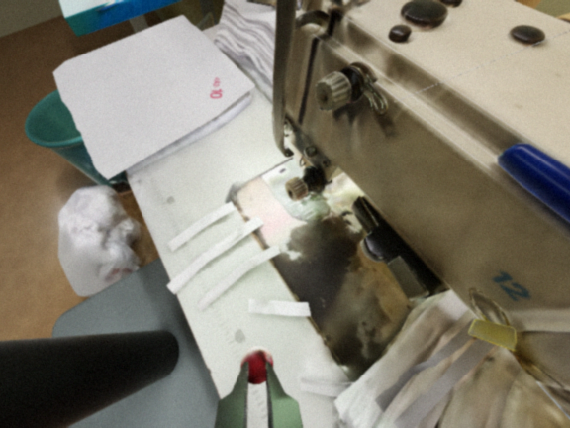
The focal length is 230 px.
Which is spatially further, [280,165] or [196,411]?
[196,411]

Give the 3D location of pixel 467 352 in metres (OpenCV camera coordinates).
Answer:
(0.143, 0.112, 0.210)

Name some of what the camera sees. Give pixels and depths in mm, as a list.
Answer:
- white fabric panel (118, 78): 383 mm
- short loose strip (195, 227): 283 mm
- long loose strip (211, 253): 268 mm

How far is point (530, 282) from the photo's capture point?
0.308 ft

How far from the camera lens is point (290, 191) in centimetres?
18.1

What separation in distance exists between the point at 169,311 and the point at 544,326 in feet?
2.578

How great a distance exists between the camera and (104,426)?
53.8 centimetres

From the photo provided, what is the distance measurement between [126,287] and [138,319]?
116 millimetres

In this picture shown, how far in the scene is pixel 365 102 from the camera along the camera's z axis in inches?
4.41

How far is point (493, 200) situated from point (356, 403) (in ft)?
0.651

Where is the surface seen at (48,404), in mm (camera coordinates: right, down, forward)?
(-298, 237, 240)

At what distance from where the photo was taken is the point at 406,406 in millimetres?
191

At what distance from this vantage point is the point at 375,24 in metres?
0.107

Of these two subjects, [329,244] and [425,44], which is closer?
[425,44]

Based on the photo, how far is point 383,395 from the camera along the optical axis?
0.204m

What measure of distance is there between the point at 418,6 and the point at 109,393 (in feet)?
1.935

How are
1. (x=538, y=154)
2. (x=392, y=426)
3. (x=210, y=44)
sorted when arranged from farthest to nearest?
(x=210, y=44) > (x=392, y=426) > (x=538, y=154)

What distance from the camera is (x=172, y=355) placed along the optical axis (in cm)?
58.2
